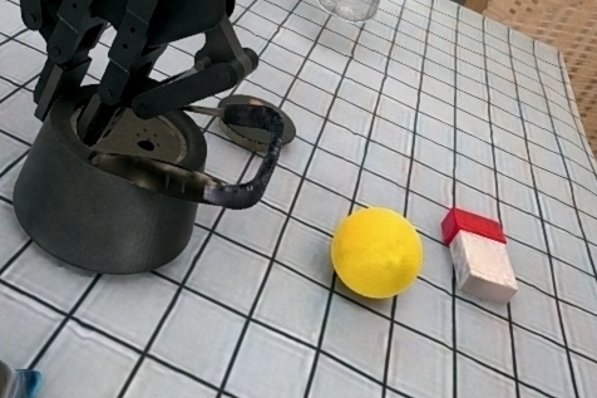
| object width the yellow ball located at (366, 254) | 0.050 metres |
